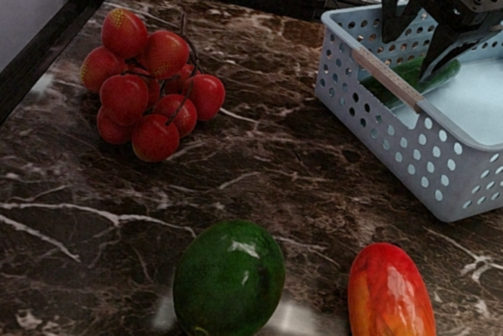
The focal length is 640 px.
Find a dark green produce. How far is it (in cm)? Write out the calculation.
Pixel: (227, 274)
Endpoints: (173, 277), (285, 277)
Size in pixels = 285 − 173 = 112 px
Real size ≈ 6.7 cm
Depth = focal length × real size / size in pixels = 640 × 6.7 / 112 = 38.3 cm
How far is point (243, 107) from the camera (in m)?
0.60
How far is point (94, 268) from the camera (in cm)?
43.2
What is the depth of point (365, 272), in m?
0.41
